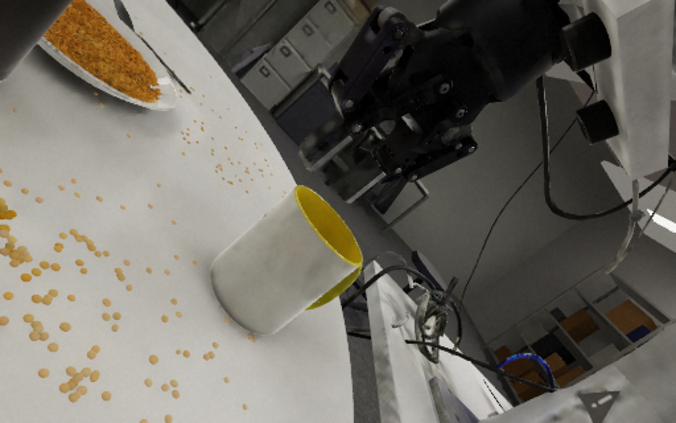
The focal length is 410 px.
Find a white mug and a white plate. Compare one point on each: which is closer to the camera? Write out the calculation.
White mug: pixel (266, 274), depth ≈ 30.0 cm
White plate: pixel (161, 76), depth ≈ 48.0 cm
Depths: 30.0 < 48.0
Closer: white mug
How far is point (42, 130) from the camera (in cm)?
28.3
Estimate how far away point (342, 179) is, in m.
0.314
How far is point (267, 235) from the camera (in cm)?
30.4
